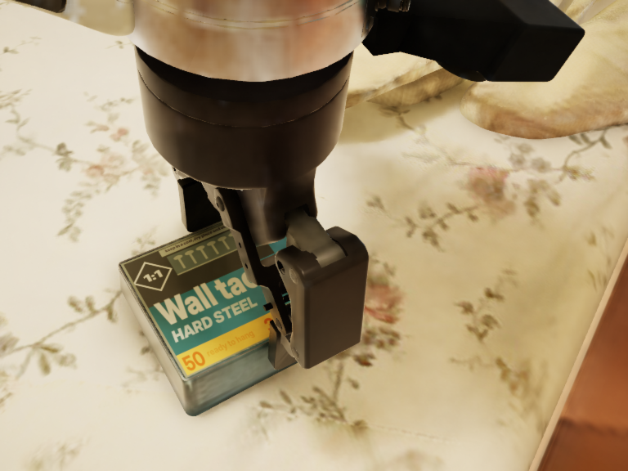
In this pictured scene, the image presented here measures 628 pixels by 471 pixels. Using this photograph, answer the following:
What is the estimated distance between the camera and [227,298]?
14.41 inches

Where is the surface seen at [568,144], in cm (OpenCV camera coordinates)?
(17.1, -6.1, 50.3)

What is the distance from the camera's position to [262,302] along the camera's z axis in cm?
36.6

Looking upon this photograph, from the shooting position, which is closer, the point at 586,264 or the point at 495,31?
the point at 495,31

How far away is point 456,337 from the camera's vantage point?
1.315 ft

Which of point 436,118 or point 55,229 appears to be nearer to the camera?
point 55,229

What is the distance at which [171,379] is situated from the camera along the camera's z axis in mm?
362

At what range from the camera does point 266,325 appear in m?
0.357

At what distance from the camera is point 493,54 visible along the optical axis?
9.59 inches

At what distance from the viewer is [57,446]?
1.147 feet

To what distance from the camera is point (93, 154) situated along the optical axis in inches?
17.93

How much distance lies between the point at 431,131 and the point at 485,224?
80 millimetres

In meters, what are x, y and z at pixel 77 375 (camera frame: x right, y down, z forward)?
(-0.116, 0.069, 0.368)

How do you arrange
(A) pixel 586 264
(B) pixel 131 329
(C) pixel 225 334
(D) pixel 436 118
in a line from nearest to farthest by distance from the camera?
(C) pixel 225 334, (B) pixel 131 329, (A) pixel 586 264, (D) pixel 436 118

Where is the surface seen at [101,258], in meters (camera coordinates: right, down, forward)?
(-0.116, 0.013, 0.409)

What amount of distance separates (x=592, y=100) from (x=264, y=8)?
14.11 inches

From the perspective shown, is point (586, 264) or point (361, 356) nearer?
point (361, 356)

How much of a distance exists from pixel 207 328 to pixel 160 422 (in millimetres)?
51

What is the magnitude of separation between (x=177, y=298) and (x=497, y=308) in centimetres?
17.5

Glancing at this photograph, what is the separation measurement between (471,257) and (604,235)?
9.6cm

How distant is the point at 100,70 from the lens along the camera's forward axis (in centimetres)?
49.7

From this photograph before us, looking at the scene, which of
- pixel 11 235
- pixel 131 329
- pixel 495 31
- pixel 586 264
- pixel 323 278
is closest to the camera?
pixel 495 31

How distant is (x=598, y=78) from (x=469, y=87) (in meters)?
0.085
